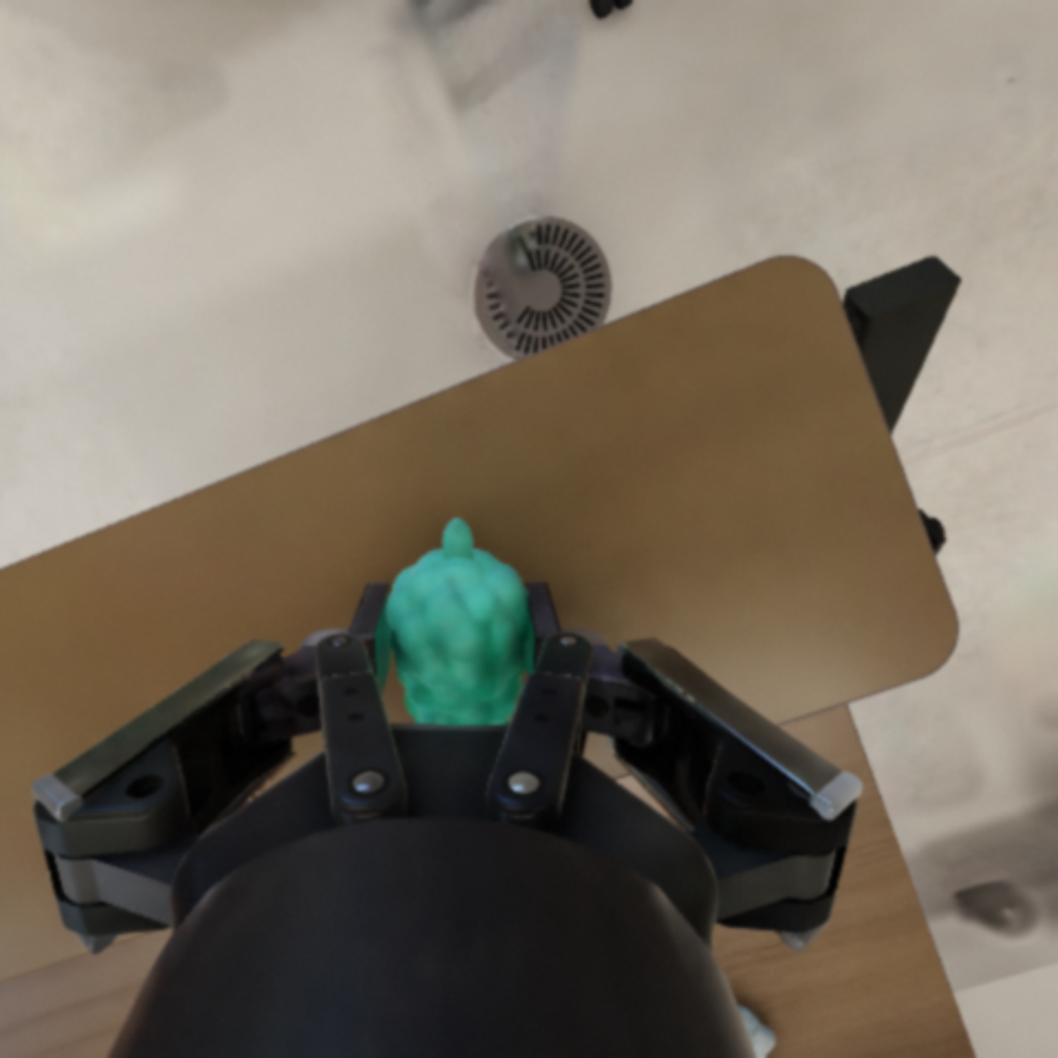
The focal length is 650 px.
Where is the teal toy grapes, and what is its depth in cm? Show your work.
Position in the image: (450, 629)
Edge pixels: (388, 621), (529, 621)
Size in the image = 529 - 388 = 141 px
Real size ≈ 3.9 cm
Depth = focal length · real size / size in the image = 650 · 3.9 / 141 = 18.0 cm
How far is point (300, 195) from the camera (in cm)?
104.3
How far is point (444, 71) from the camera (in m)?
1.01
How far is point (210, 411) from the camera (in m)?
1.08
